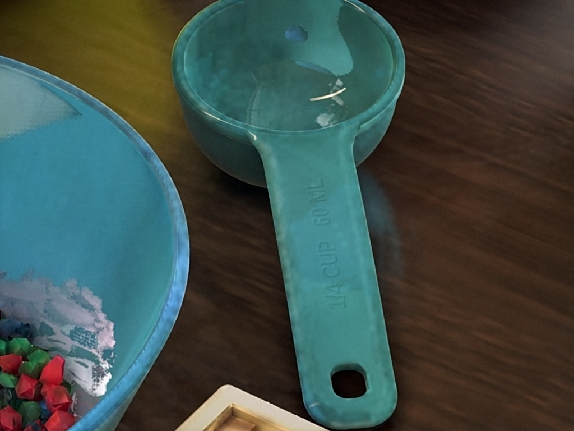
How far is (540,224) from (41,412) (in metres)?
0.156

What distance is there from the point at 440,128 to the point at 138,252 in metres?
0.162

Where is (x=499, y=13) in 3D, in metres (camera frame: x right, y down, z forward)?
(0.066, -0.063, 0.603)

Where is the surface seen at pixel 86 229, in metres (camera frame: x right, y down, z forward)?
(-0.045, 0.003, 0.432)

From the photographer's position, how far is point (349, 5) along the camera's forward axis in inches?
20.84

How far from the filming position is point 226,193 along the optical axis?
52.2 centimetres

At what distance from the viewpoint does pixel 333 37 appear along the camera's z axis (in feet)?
1.772

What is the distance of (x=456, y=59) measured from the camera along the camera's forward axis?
580 millimetres

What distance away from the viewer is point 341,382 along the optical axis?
0.460 metres

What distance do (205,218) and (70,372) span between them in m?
0.094

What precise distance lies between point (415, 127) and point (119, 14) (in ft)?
0.355

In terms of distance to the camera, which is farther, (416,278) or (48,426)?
(416,278)

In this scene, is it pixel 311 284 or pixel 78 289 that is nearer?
pixel 78 289

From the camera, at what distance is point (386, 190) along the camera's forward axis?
0.524 metres

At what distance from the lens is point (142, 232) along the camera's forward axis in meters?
0.411

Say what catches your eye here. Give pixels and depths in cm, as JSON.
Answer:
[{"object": "blue scoop", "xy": [329, 73], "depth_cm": 54.4}]

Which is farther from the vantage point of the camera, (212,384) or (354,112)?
(354,112)

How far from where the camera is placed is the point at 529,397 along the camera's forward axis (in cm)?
45.6
